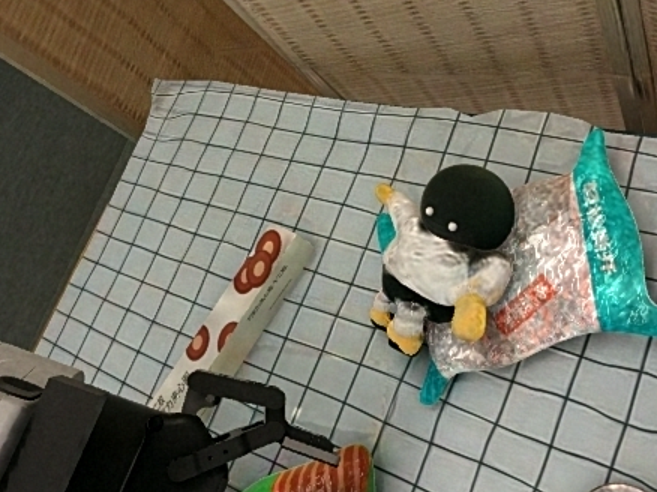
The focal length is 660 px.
<question>What's the range from the camera to point 218,54? No need to be exact.</question>
<answer>51 inches</answer>
<question>Work out how far point 530,329 is from the camera's viewpoint. No need to be exact.</question>
<answer>20 inches</answer>
<question>Is it point 195,263 or point 617,159 that's farther from the camera?</question>
<answer>Point 195,263</answer>
<question>From where the camera is, is point 441,332 the more distant one compared to point 467,8? Return a boolean.</question>
<answer>False</answer>
<question>How far away does point 206,143 sit from the point where this was shot? No need to be exact.</question>
<answer>33 inches</answer>
<question>Point 195,263 and point 530,329: distance? No need to be exact.</question>
<answer>16 inches</answer>
<question>how far apart point 617,159 and point 206,143
No need to be exact.</question>
<answer>19 inches</answer>
